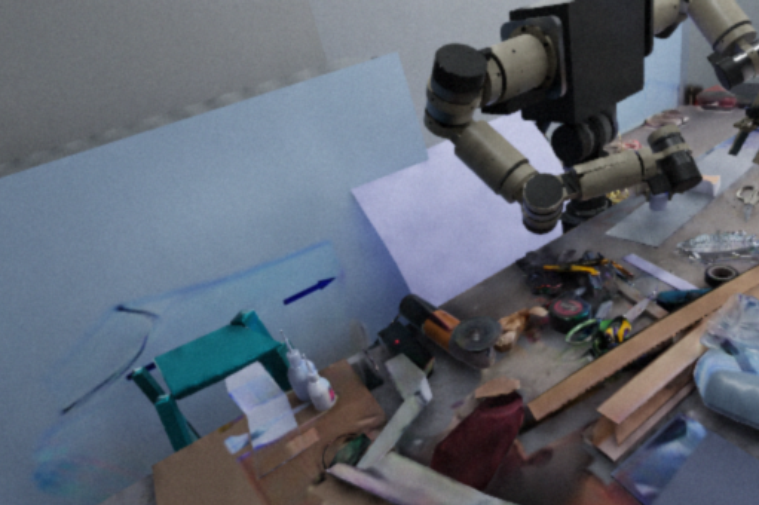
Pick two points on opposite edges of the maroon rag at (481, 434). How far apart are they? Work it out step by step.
Physical size ~ 9.2 cm
Edges: (459, 422), (509, 451)
Apparent size = sqrt((509 - 459)**2 + (451 - 422)**2) = 58 px
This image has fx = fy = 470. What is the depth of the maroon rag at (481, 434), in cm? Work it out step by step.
Depth = focal length * physical size / apparent size = 470 * 9.2 / 58 = 74.6 cm
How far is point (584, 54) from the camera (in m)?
1.093
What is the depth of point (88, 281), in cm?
146.8
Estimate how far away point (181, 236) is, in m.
1.569
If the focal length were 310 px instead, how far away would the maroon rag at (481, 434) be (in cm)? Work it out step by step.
Depth = focal length * physical size / apparent size = 310 * 9.2 / 58 = 49.2 cm
